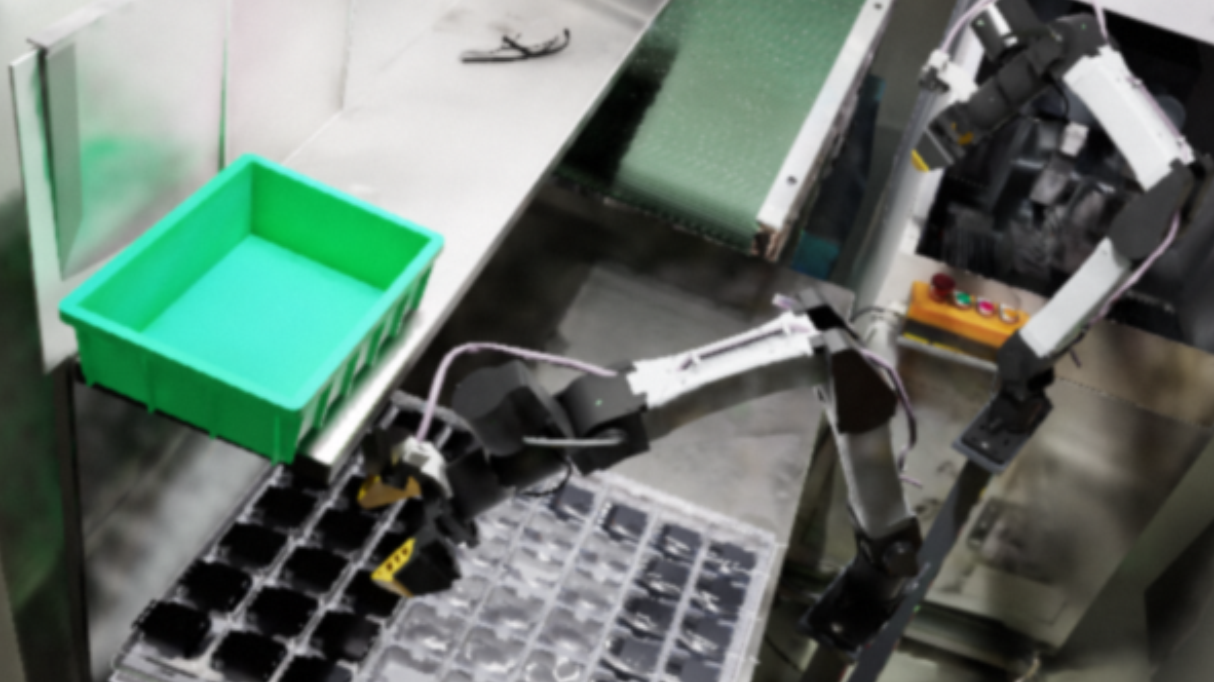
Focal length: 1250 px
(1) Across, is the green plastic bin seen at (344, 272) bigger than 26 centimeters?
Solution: nope
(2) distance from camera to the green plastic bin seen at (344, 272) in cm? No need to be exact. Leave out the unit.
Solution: 103
